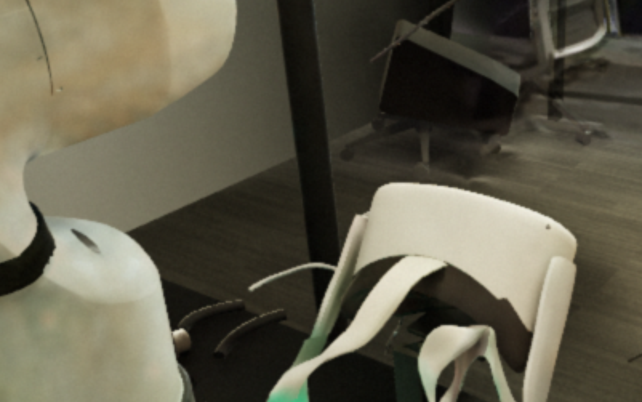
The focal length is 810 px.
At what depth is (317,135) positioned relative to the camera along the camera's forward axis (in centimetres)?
79.1

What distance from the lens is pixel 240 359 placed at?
79.8cm

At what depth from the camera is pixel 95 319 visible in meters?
0.371

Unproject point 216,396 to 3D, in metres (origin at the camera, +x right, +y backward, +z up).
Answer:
(-0.093, -0.749, -0.178)

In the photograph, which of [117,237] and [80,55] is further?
[117,237]

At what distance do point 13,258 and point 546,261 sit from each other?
0.345 m

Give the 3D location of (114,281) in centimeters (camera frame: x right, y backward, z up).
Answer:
(-9.2, -38.0, -3.6)

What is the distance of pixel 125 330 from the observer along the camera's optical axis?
1.264 ft

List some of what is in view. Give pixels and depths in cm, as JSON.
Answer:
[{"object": "white vr headset", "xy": [436, 225], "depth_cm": 57.8}]

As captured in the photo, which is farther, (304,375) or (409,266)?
(409,266)

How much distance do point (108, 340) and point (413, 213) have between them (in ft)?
0.897

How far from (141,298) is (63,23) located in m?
0.130

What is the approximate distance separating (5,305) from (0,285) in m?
0.013

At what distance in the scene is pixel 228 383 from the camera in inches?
30.10

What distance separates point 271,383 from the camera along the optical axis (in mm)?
756

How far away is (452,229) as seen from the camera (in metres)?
0.569

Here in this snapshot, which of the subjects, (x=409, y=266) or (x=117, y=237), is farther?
(x=409, y=266)

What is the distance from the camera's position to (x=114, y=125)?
0.387 m
